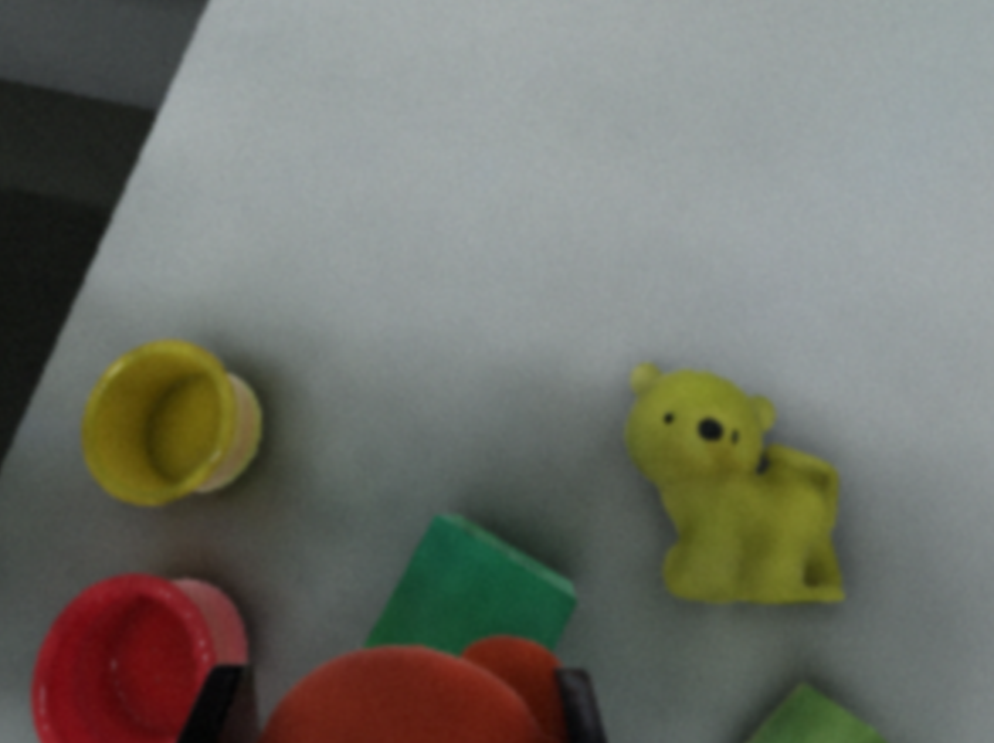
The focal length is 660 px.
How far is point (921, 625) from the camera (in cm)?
23.7
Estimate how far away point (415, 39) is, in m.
0.34
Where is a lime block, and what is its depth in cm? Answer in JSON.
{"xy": [812, 741], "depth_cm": 20.4}
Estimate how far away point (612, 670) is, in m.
0.25
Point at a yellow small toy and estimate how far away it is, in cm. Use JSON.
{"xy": [717, 503], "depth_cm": 22.7}
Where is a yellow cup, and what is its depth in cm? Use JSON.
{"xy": [178, 388], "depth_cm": 29.6}
